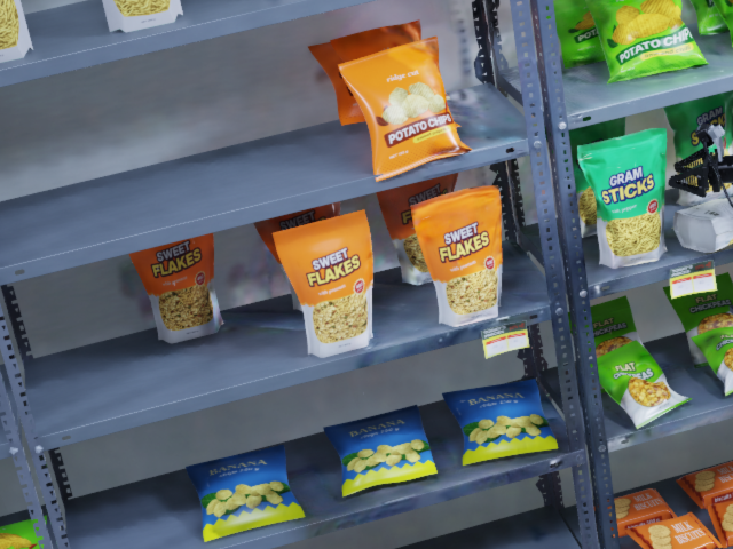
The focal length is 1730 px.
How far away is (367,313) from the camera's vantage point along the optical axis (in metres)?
3.56

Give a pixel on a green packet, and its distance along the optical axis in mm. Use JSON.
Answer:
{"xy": [624, 162], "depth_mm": 3592}

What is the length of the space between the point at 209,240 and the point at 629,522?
1218 mm

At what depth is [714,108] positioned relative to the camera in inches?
150.33

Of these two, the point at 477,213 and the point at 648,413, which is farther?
the point at 648,413

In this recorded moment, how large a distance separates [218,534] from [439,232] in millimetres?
806

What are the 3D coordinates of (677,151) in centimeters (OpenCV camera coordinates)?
(69.5, -27.5, 386.1)

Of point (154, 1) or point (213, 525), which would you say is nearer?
point (154, 1)

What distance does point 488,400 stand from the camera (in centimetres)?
388.9

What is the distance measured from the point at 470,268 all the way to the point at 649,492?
0.95 meters

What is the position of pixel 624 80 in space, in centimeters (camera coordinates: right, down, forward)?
(53.6, -40.3, 358.9)

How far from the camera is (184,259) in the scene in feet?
12.13

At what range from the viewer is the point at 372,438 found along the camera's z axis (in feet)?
12.54

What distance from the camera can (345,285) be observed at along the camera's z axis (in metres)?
3.50

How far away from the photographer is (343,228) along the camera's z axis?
350.3cm

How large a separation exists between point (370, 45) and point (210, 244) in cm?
55.9

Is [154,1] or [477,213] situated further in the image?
[477,213]

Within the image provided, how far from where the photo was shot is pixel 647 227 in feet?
11.90

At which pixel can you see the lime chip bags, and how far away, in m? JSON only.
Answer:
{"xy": [648, 22], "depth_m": 3.611}
